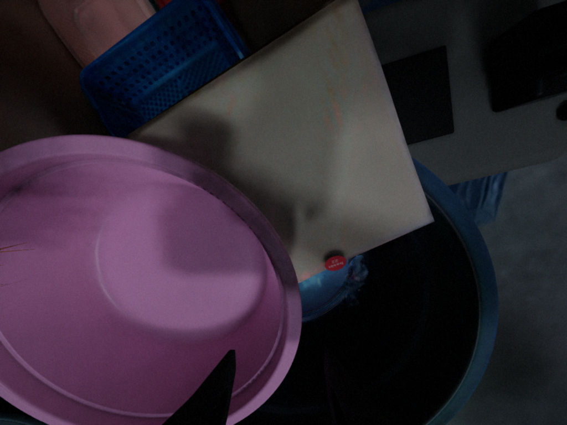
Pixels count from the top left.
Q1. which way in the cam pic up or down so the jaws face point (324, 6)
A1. up

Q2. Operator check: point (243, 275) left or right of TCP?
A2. left

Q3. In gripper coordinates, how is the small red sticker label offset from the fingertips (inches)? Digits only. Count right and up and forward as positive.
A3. [2.3, 0.2, 4.0]

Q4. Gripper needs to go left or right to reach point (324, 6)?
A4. right

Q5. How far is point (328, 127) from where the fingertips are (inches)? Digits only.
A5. 7.3

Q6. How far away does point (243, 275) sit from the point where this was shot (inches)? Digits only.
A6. 7.9

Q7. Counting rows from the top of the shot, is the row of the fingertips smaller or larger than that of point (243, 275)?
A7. larger

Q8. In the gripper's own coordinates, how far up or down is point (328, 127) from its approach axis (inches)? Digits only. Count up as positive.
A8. 6.0

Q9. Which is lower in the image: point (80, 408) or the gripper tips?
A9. point (80, 408)

